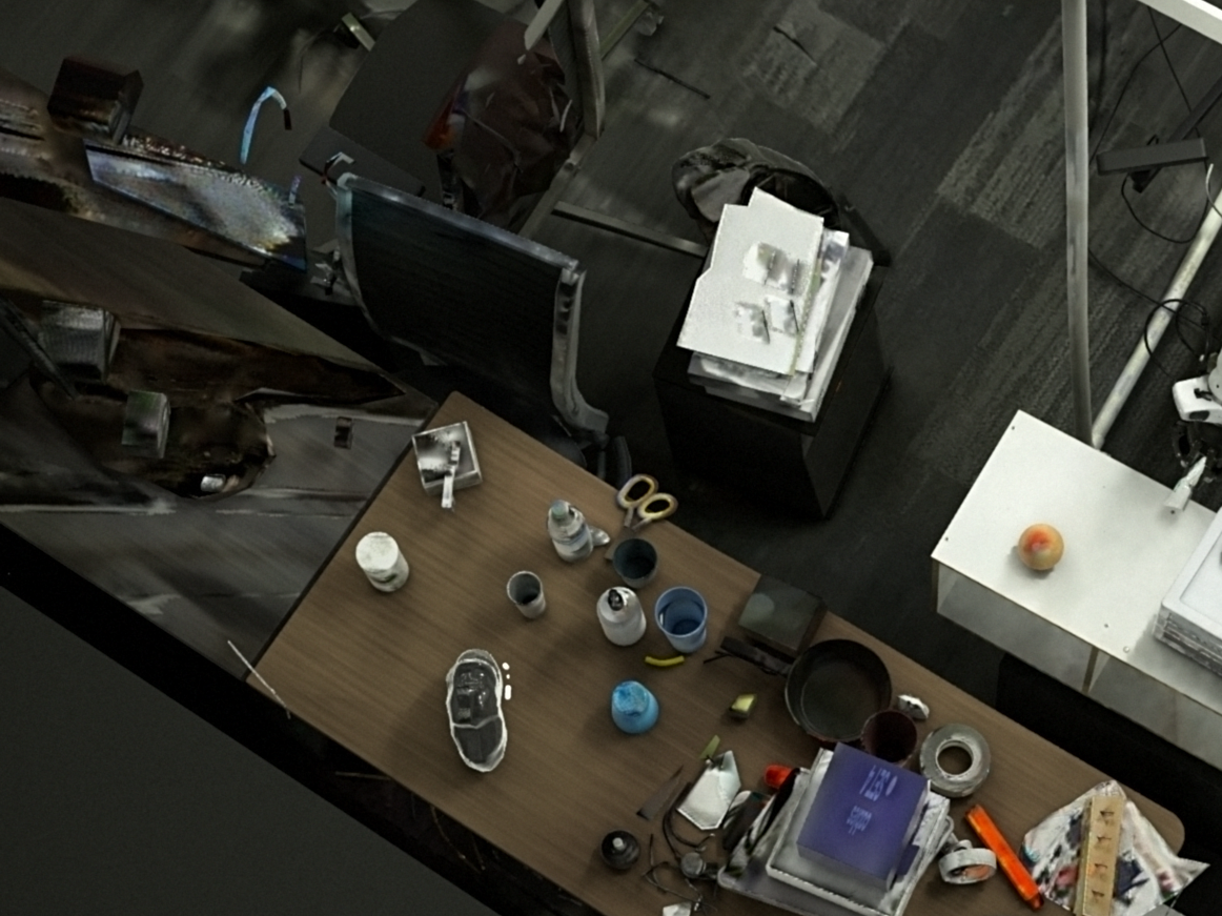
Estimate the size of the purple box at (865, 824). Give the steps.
Real size: about 19.0 cm
Edge pixels: (845, 875), (891, 763)
Apparent size = sqrt((891 - 845)^2 + (875 - 763)^2) = 121 px
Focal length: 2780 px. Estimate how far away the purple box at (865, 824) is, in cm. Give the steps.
Depth = focal length * real size / apparent size = 2780 * 19.0 / 121 = 436.5 cm
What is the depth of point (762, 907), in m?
4.513
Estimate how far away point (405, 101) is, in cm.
523.8
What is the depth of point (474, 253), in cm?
456.9
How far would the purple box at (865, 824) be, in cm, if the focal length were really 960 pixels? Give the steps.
Depth = focal length * real size / apparent size = 960 * 19.0 / 121 = 150.7 cm
